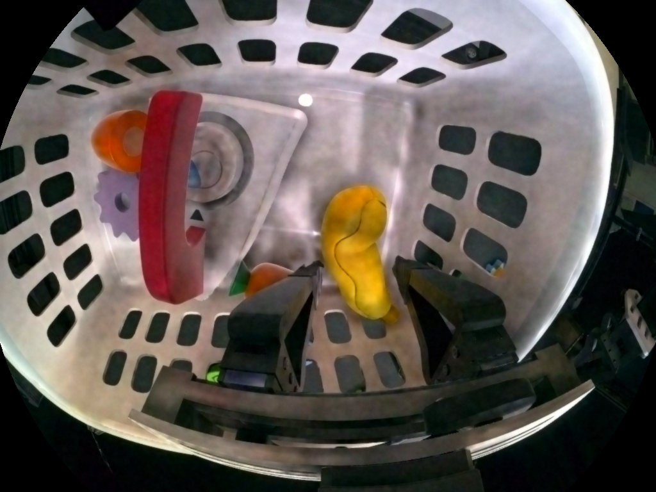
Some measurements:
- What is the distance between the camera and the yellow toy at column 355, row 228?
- Around 11.4 centimeters.
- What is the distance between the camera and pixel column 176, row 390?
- Around 5.6 centimeters.
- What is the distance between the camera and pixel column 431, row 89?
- Around 9.8 centimeters.
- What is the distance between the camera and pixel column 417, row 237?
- Around 14.6 centimeters.
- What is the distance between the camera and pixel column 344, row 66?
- Around 8.7 centimeters.
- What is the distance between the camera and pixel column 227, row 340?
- Around 19.1 centimeters.
